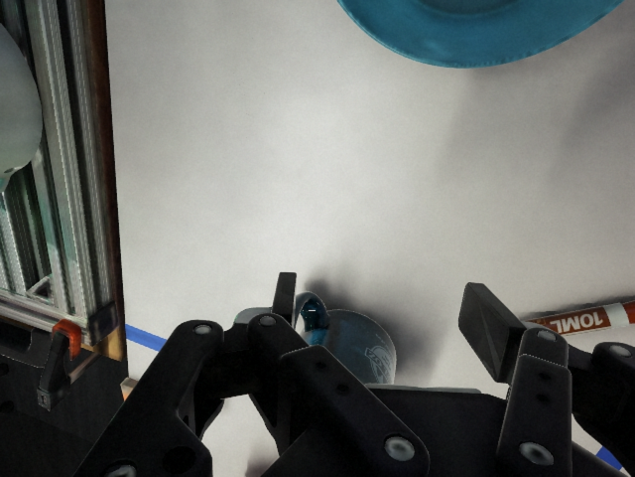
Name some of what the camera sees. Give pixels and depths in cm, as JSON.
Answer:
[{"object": "marker", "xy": [598, 316], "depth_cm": 28.9}]

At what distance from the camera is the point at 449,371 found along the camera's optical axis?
363 mm

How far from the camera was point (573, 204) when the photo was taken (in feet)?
0.912

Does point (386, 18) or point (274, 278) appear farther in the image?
point (274, 278)

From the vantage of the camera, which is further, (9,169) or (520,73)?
(9,169)

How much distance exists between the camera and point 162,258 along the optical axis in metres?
0.407

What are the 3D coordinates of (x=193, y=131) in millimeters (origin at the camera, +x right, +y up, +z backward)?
(-106, 92, -339)

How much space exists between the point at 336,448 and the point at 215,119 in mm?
300

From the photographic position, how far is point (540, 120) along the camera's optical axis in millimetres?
264

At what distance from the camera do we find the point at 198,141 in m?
0.341

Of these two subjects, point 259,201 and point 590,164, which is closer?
point 590,164

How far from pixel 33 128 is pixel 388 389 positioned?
1.165ft

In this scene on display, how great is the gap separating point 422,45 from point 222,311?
0.311 metres

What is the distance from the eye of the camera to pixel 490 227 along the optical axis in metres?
0.301

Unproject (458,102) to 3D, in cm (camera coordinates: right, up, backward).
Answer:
(9.8, 9.4, -27.3)

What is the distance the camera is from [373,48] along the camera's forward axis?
0.900 feet

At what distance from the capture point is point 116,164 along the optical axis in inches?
14.79

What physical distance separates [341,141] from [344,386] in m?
0.244
